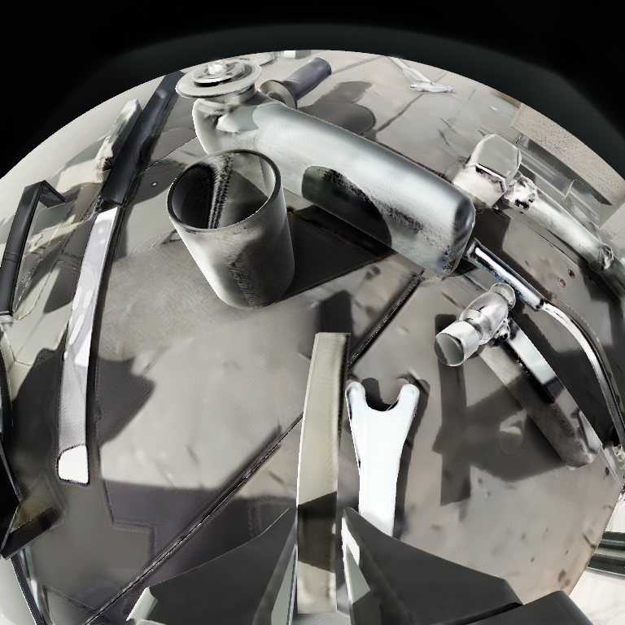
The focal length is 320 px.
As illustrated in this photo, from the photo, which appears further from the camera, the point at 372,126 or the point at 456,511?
the point at 372,126

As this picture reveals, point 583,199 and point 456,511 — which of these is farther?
point 583,199

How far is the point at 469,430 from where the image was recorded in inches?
6.65

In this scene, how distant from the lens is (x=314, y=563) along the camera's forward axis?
0.295ft

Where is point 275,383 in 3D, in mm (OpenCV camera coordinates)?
(-22, 41, 181)

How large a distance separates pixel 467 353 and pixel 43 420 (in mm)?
284

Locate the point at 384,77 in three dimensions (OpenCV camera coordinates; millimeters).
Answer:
(102, -331, 356)

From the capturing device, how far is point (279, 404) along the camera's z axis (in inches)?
6.93

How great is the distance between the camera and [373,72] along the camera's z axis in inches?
14.26

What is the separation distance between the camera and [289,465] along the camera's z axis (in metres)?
0.161

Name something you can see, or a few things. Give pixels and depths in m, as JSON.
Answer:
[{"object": "thin curved tube", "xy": [578, 334], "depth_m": 0.165}, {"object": "bent black bracket", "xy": [10, 258], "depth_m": 0.189}, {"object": "short flat bar", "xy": [324, 412], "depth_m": 0.115}, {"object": "silver spanner", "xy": [380, 481], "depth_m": 0.152}, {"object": "small silver hammer", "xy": [500, 340], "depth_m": 0.169}]

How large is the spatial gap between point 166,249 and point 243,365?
0.112 meters

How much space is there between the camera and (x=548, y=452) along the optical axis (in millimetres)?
159

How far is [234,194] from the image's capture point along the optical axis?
0.189 metres

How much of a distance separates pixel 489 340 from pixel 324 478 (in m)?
0.133

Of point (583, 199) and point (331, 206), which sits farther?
point (583, 199)

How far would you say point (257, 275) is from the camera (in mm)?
168

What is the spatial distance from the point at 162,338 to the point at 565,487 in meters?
0.295
